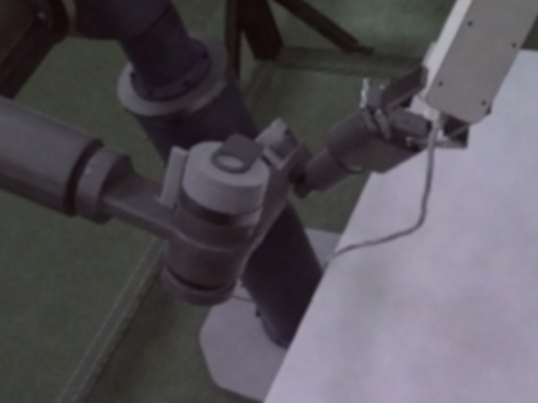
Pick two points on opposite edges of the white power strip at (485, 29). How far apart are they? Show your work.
Actual size ~ 7.4 cm
Edges: (451, 12), (521, 47)
Size in the image = sqrt((521 - 451)**2 + (47 - 12)**2) = 78 px
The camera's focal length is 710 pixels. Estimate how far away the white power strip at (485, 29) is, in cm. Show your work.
Depth = focal length * actual size / size in the image = 710 * 7.4 / 78 = 67.4 cm
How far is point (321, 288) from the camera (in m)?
1.07
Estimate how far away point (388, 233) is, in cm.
109.5
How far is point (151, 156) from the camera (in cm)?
226.3
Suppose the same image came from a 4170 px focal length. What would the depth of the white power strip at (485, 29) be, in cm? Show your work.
Depth = focal length * actual size / size in the image = 4170 * 7.4 / 78 = 395.6 cm
